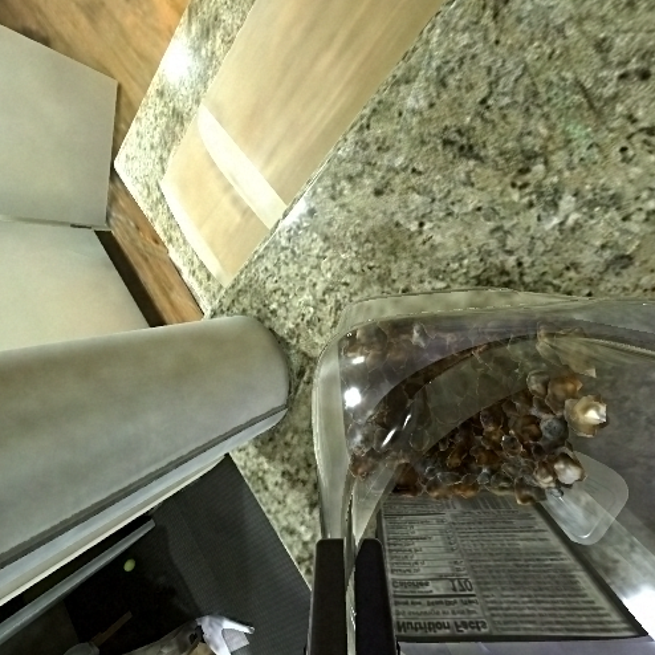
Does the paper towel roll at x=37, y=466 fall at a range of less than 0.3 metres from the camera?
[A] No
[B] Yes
[B] Yes
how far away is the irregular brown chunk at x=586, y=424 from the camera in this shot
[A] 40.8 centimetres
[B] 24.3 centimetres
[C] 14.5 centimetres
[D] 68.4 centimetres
[C] 14.5 centimetres
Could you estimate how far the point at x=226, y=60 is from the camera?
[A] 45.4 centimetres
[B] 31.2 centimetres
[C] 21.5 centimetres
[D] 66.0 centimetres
[A] 45.4 centimetres
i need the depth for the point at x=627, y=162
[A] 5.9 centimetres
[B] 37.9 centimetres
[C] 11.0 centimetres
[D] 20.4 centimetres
[D] 20.4 centimetres
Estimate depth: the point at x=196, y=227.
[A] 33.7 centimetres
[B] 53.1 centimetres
[B] 53.1 centimetres
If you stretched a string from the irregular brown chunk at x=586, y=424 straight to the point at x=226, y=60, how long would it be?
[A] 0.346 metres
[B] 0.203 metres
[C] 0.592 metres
[C] 0.592 metres
